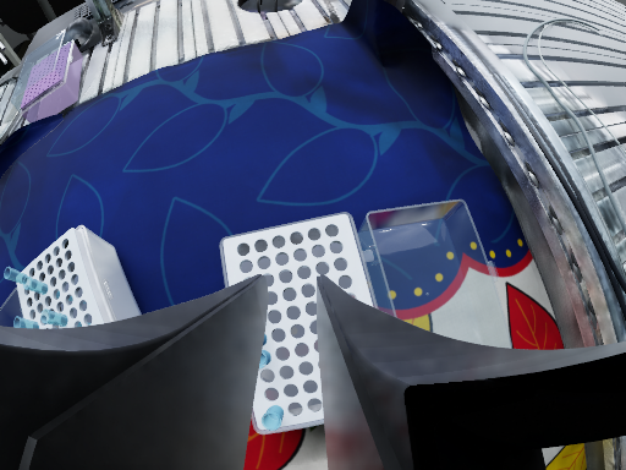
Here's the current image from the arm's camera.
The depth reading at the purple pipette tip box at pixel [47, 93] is 0.269 metres.
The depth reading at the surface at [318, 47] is 0.327 metres.
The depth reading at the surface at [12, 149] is 0.280 metres.
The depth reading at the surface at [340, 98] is 0.295 metres.
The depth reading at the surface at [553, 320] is 0.216 metres.
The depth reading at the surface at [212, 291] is 0.229 metres.
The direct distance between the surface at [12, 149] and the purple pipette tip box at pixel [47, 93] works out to 0.099 metres.
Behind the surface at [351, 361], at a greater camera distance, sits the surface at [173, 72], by 0.285 metres.
